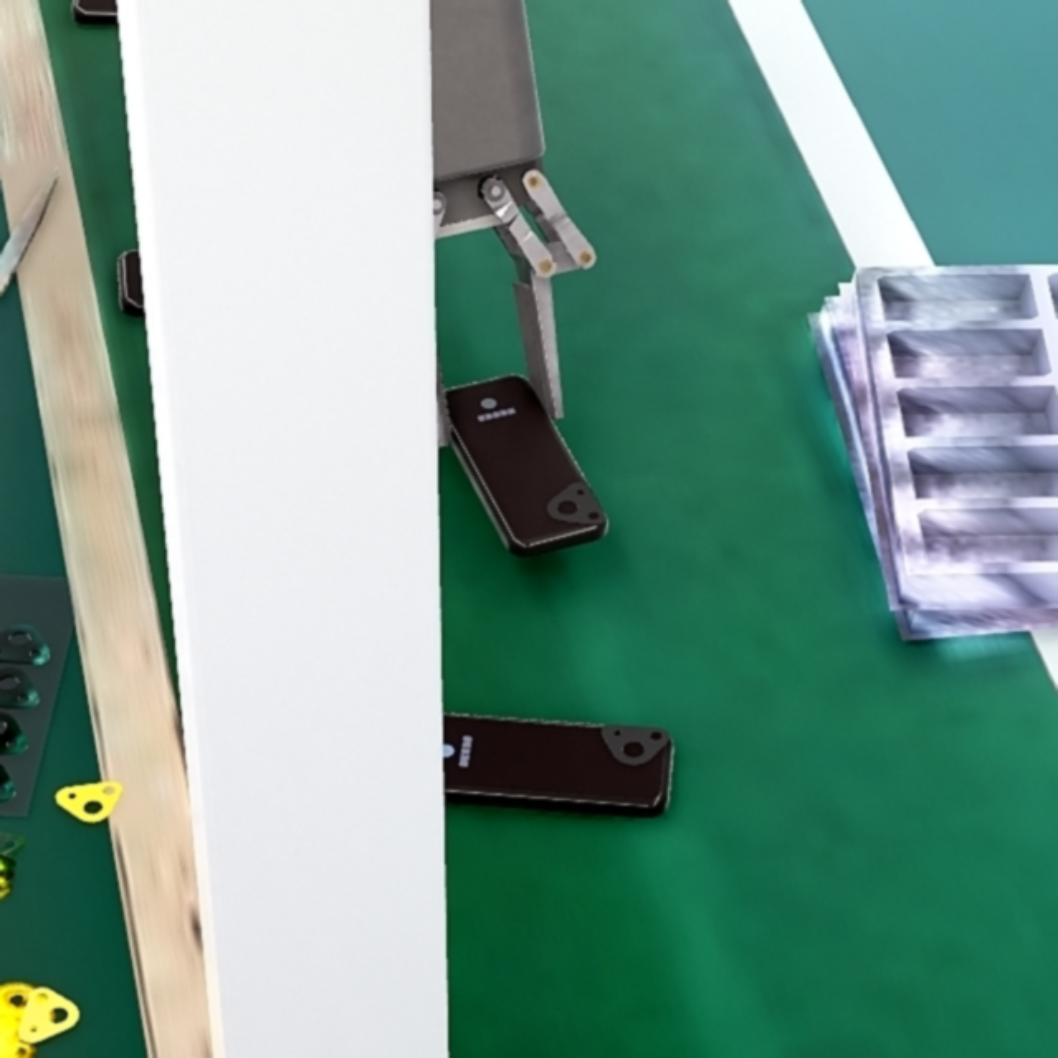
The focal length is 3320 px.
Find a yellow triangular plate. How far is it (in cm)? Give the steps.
Location: (43, 1030)
Edges: (25, 1011), (71, 1026)
Size in pixels = sqrt((71 - 25)^2 + (1026 - 1011)^2) = 48 px
Actual size ≈ 2.0 cm
Distance = focal length * actual size / size in pixels = 3320 * 2.0 / 48 = 138.3 cm
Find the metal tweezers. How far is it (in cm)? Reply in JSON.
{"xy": [25, 230], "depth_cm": 168.9}
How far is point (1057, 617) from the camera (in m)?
1.48
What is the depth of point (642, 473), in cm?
156.1
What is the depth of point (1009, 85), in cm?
179.9
